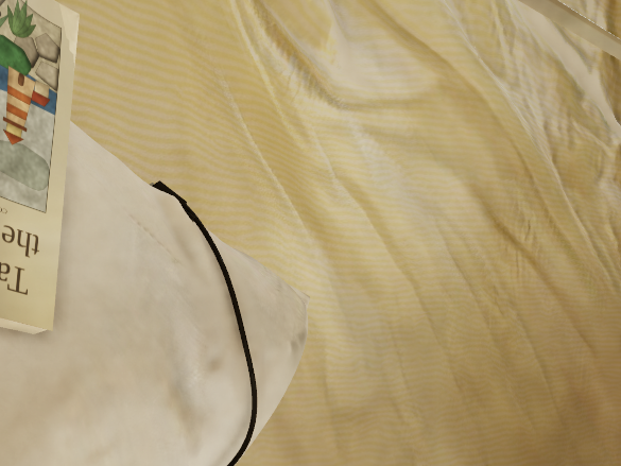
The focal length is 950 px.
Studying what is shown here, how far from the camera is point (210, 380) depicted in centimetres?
60.7

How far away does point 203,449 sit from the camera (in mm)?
611

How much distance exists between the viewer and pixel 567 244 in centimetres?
125.6

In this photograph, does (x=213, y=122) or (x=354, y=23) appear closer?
(x=213, y=122)

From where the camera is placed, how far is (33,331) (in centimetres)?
50.2

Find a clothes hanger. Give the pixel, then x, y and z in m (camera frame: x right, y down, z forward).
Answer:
(547, 9), at (0.086, -0.082, 0.348)

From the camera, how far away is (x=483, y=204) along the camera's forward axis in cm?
112.9

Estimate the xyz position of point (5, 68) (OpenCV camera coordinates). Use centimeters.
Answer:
(-16.5, -8.9, 51.1)

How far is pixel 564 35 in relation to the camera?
136.4 centimetres

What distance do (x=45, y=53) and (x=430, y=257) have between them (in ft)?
1.982

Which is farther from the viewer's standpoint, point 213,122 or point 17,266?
point 213,122

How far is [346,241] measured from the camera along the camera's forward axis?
1007 mm

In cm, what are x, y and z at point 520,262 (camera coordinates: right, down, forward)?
(26.5, 3.7, 120.2)

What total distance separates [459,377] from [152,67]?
503mm

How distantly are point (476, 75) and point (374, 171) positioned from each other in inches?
7.38

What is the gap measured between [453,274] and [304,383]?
0.761 ft

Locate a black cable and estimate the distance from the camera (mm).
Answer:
[161, 188], 649 mm

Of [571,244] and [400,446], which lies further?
[571,244]

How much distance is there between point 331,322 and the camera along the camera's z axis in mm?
984
